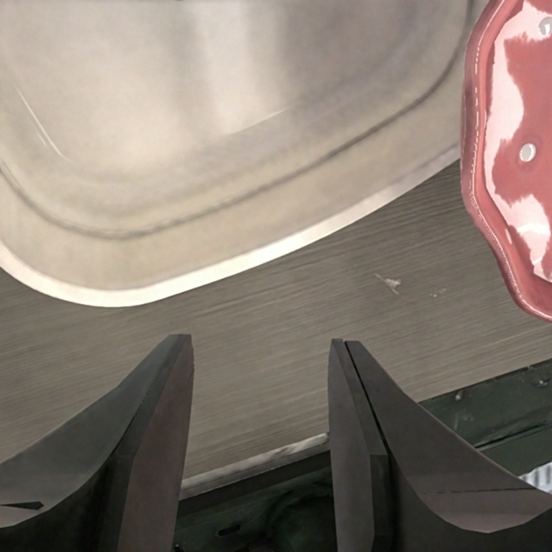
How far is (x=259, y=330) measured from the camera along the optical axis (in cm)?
40.3

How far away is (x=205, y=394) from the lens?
0.411 meters

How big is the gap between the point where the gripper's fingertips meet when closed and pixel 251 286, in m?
0.247

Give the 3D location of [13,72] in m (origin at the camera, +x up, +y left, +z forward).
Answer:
(0.100, 0.129, 0.312)

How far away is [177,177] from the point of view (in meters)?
0.347

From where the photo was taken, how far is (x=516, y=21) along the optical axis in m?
0.224

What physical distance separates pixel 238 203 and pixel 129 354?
125mm

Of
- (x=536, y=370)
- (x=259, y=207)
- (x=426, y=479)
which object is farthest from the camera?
(x=536, y=370)

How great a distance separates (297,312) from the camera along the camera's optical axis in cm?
40.5

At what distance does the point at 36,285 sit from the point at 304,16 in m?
0.195

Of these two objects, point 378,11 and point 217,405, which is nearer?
point 378,11

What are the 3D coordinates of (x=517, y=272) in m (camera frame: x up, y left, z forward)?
(0.001, -0.091, 0.240)

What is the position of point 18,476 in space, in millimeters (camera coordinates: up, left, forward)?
(-25, 32, 78)

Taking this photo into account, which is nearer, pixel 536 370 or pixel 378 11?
pixel 378 11

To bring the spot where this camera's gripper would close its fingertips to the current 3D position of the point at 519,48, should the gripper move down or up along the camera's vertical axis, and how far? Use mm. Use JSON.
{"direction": "up", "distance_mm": 95}

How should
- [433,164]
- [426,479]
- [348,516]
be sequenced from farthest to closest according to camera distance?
[433,164] > [348,516] > [426,479]

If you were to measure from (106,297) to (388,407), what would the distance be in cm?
20.2

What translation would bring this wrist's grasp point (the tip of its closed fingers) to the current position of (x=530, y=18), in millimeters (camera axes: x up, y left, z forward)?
(104, -92, 80)

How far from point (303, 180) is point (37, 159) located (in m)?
0.137

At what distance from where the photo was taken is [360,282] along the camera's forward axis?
0.409 m

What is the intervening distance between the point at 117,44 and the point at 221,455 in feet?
0.876

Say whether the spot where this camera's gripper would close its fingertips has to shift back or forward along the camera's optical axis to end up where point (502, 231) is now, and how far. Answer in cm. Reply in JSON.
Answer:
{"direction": "forward", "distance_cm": 9.2}

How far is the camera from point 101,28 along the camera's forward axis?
1.032 ft

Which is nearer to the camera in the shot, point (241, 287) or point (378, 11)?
point (378, 11)

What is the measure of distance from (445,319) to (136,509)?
37.2 centimetres

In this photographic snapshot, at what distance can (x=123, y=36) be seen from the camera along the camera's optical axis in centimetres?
31.8

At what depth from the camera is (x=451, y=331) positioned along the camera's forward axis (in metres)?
0.442
